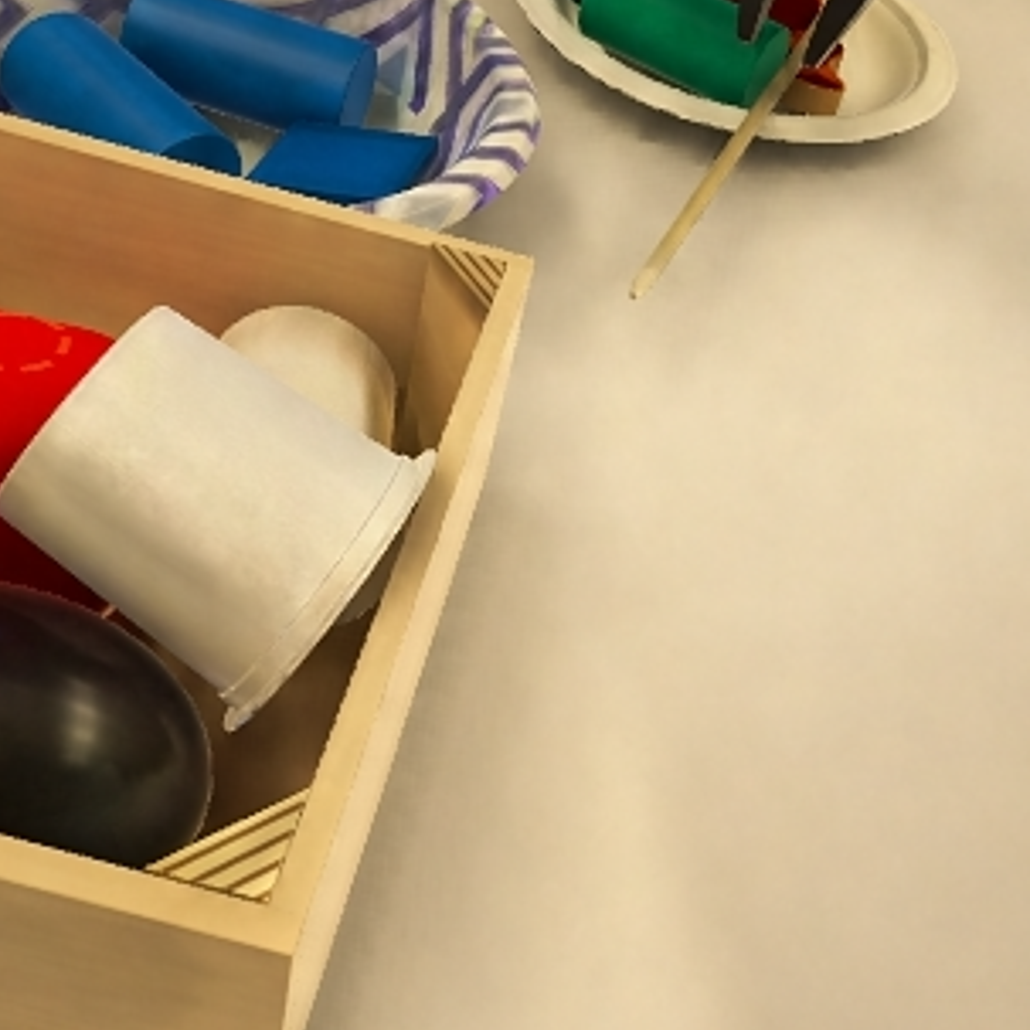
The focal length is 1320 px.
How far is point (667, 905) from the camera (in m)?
0.22
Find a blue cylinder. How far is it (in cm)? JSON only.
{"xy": [236, 59], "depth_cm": 33.3}
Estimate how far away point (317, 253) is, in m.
0.24
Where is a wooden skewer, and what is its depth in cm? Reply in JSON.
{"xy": [701, 198], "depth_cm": 33.6}
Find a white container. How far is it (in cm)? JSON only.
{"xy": [300, 518], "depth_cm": 17.6}
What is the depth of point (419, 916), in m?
0.21
